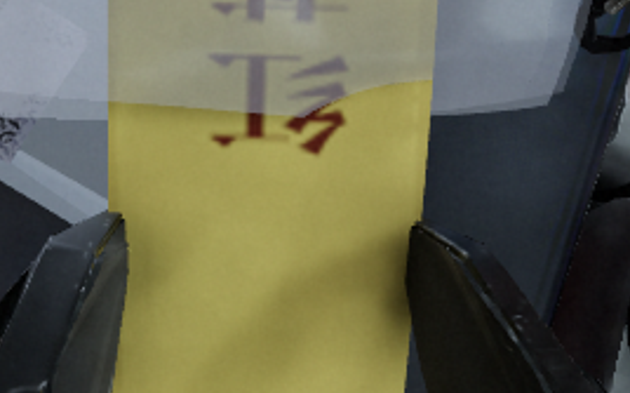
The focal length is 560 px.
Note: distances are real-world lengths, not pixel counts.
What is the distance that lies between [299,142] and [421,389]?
22.7cm

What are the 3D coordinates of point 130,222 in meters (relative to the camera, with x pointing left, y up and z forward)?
(0.034, -0.005, 0.096)

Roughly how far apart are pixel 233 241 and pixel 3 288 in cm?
21.4

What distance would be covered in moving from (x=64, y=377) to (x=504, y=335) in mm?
51

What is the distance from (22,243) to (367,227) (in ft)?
0.728

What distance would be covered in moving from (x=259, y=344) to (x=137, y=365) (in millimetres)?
23

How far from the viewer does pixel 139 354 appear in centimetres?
10.1

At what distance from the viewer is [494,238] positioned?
0.995 ft

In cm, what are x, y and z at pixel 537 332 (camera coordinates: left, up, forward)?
(-2.5, -1.6, 7.1)

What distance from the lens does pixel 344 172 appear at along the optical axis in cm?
10.1

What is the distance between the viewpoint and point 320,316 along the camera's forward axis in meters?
0.105

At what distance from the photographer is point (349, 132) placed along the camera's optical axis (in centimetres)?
10.0

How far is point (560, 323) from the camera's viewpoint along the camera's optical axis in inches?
14.64

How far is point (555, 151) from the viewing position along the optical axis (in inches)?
12.27

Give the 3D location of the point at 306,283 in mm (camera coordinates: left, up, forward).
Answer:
(3, -16, 103)

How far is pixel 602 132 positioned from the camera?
31.7 cm

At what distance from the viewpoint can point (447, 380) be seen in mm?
87
